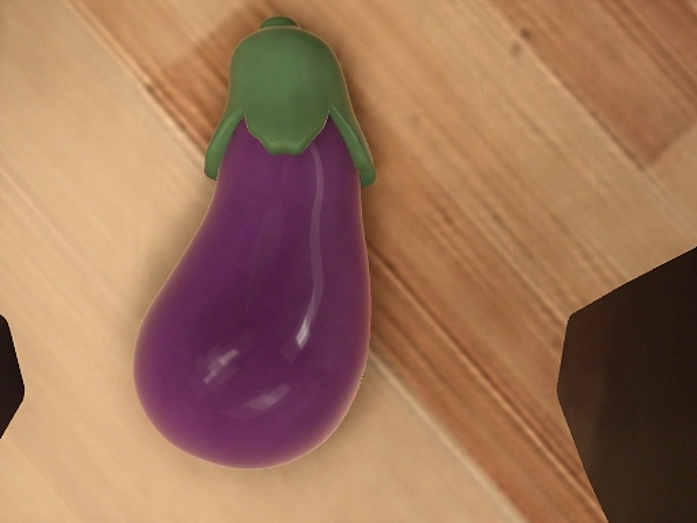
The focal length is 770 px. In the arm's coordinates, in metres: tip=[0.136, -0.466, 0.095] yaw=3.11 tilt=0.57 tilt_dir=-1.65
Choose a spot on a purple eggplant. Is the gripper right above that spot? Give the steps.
Purple eggplant: pixel (282, 312)
Spot straight below the gripper: (298, 341)
Gap right in the picture ≈ -0.002 m
Gap up in the picture ≈ 0.005 m
Picture right, in the arm's axes = (cos(yaw), sin(yaw)) = (cos(3.11), sin(3.11)) = (-1.000, 0.032)
Picture up, in the arm's axes = (-sin(yaw), cos(yaw)) = (-0.032, -1.000)
Move = gap right × picture right + gap up × picture up = -0.002 × (-1.000, 0.032) + 0.005 × (-0.032, -1.000) = (0.002, -0.005) m
New position = tip + move = (0.136, -0.466) + (0.002, -0.005) = (0.138, -0.471) m
Distance to move = √(0.002² + (-0.005)²) = 0.005 m
Lined up (within 0.02 m)? 0.005 < 0.02, so yes
